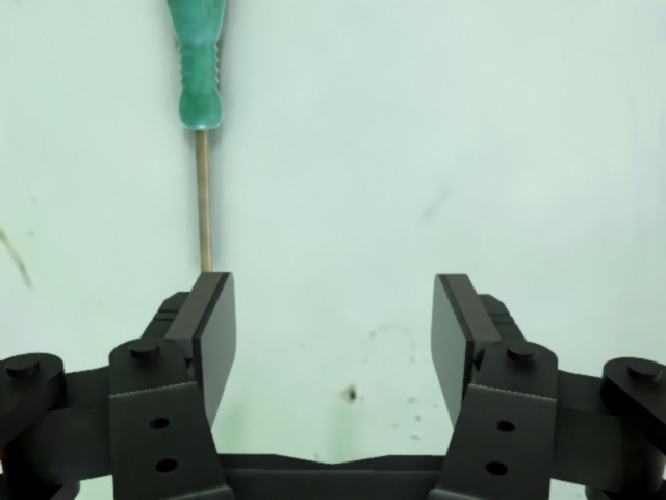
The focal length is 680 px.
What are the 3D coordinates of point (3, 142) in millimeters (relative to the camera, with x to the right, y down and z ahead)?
(-154, -50, 316)

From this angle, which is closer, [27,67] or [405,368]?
[27,67]

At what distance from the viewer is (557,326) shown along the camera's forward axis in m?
0.355

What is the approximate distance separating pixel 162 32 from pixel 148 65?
1.6 centimetres

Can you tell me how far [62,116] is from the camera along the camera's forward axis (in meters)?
0.310

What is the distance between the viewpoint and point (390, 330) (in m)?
0.359

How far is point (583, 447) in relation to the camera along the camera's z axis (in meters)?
0.110

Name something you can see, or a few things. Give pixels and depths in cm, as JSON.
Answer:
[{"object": "teal handled screwdriver", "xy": [199, 53], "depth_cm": 27.6}]

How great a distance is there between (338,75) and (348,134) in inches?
1.08

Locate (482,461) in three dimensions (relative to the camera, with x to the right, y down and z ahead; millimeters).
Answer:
(18, 25, 79)

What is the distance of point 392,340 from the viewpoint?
36.2 cm

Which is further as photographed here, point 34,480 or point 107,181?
point 107,181

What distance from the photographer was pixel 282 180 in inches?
12.65

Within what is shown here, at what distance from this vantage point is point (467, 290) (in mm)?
144

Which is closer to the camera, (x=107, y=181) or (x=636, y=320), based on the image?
(x=107, y=181)

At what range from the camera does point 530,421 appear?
87mm

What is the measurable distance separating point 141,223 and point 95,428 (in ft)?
0.769

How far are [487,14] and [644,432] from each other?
22.3 centimetres
